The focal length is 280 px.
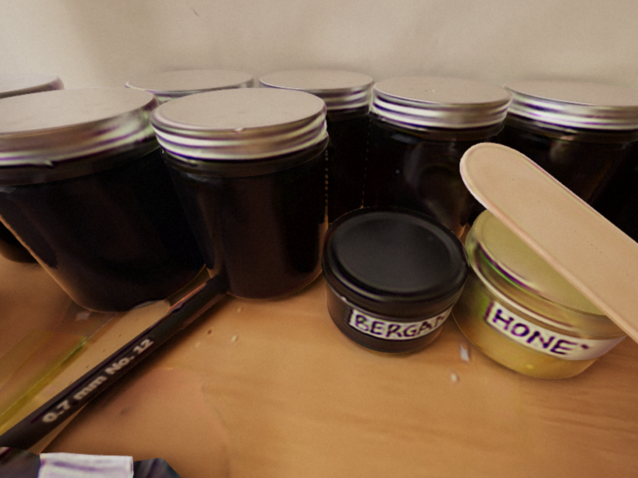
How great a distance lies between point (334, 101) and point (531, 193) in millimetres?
119

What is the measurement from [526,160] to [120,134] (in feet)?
0.456

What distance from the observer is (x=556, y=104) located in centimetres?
13.0

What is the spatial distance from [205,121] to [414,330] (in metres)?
0.116

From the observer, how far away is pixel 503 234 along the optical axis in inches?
4.72

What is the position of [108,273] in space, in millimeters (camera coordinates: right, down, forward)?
(-95, 16, 132)

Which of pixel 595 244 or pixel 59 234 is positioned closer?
pixel 595 244

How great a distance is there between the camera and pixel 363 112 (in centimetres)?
16.6

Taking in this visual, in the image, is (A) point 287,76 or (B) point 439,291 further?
(A) point 287,76

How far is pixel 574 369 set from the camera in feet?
0.355

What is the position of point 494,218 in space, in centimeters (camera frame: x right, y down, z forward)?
(8.5, -1.0, 12.9)

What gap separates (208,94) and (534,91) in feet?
0.573

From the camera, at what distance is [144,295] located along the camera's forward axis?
0.146 m

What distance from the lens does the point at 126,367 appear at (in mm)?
122

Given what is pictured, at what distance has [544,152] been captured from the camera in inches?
5.56

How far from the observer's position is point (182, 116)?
0.111 meters
